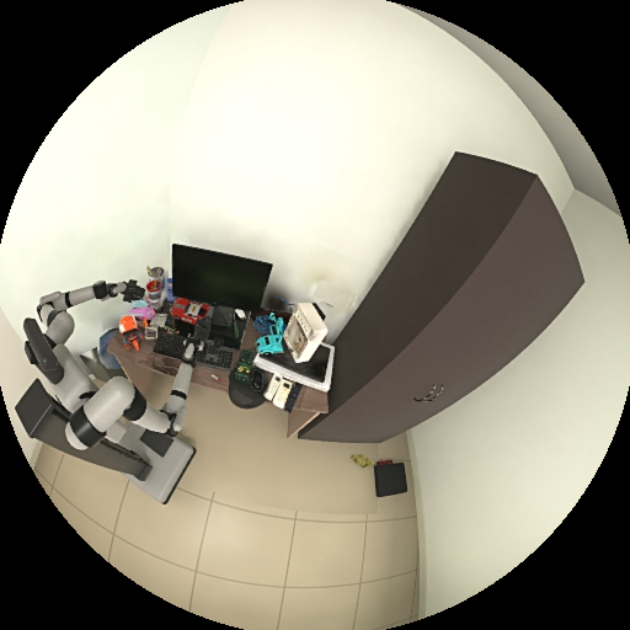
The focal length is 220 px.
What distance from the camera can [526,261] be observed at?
487 millimetres

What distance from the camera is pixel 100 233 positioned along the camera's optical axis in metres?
0.706

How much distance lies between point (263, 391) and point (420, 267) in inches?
35.48

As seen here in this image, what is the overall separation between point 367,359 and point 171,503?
158.7 centimetres

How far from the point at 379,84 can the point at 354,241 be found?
0.857m

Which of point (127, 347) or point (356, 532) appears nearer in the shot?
point (127, 347)

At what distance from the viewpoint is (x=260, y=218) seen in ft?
3.477

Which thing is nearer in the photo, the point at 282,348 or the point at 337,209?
the point at 337,209

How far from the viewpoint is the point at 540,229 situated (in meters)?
0.401

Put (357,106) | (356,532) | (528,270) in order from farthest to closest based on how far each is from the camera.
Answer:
(356,532) > (357,106) > (528,270)

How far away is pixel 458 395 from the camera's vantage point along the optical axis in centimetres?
113.2

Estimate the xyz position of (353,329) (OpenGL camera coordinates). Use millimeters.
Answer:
(220, -80, -1245)

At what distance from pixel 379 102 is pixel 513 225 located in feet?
2.558

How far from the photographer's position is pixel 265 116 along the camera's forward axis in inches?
27.38

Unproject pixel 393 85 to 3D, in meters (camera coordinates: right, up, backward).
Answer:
(0.349, 1.026, -0.565)

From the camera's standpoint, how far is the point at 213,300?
1.018 meters

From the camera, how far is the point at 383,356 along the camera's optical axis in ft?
2.933
